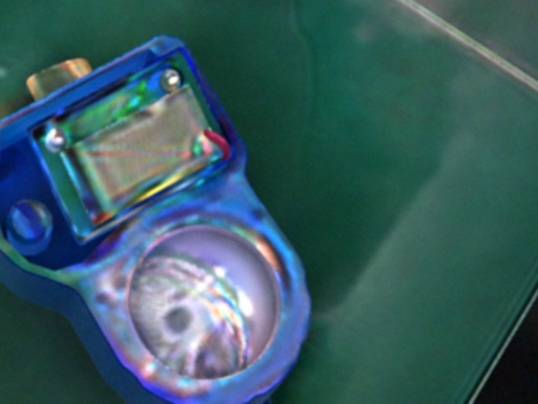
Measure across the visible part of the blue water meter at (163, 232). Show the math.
Actual size ≈ 10.4 cm
Endpoints: (28, 300), (252, 189)
Size in pixels = √((252 − 28)² + (300 − 189)²) = 250 px
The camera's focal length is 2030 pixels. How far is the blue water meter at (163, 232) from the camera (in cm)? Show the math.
Depth = focal length × actual size / size in pixels = 2030 × 10.4 / 250 = 84.4 cm
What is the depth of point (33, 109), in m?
0.78
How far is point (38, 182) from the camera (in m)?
0.82
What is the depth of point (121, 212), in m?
0.78
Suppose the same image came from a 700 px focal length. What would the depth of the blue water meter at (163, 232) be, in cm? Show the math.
Depth = focal length × actual size / size in pixels = 700 × 10.4 / 250 = 29.1 cm
